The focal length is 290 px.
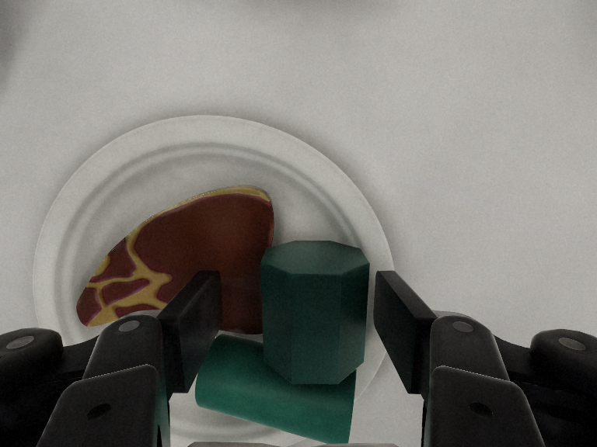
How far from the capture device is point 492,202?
5.16 inches

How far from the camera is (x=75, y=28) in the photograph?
12.0cm

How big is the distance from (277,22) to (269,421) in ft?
0.511

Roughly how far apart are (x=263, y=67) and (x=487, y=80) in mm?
93

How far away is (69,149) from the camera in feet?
0.422

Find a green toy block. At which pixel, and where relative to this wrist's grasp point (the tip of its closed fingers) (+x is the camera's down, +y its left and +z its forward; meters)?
(311, 291), offset (-0.004, -0.005, -0.022)

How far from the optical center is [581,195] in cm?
13.0

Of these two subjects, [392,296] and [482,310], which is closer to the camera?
[392,296]

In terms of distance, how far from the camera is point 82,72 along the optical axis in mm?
123

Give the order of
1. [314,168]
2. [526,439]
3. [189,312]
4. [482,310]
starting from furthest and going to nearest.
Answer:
[482,310] → [314,168] → [189,312] → [526,439]

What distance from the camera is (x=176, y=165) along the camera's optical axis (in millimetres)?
120

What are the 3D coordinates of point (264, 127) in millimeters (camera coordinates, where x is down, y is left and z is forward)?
(-36, 13, 110)

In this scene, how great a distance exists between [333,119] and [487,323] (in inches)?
4.76

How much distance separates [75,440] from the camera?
3.2 cm

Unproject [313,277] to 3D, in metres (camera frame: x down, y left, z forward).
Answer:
(0.017, -0.005, 0.091)

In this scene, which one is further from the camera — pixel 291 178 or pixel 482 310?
pixel 482 310

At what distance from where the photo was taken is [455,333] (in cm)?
6.2

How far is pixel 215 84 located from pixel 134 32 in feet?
0.126
